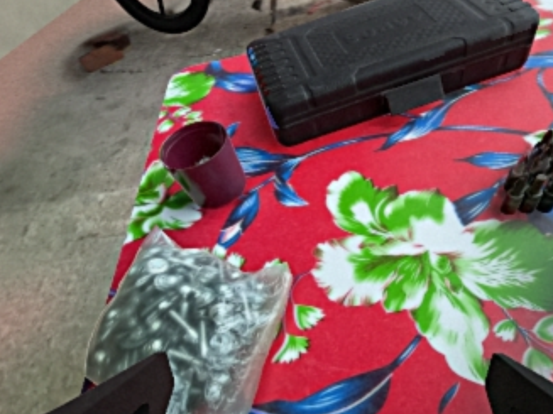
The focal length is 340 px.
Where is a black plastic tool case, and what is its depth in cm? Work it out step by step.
Location: (442, 36)
Endpoints: (260, 99), (532, 7)
Size in the image = √((532 − 260)² + (99 − 7)²) = 287 px
Actual size ≈ 24.3 cm
Depth = focal length × actual size ÷ size in the image = 340 × 24.3 ÷ 287 = 28.8 cm
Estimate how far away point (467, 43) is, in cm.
28.4
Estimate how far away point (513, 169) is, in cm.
24.1
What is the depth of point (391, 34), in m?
0.305
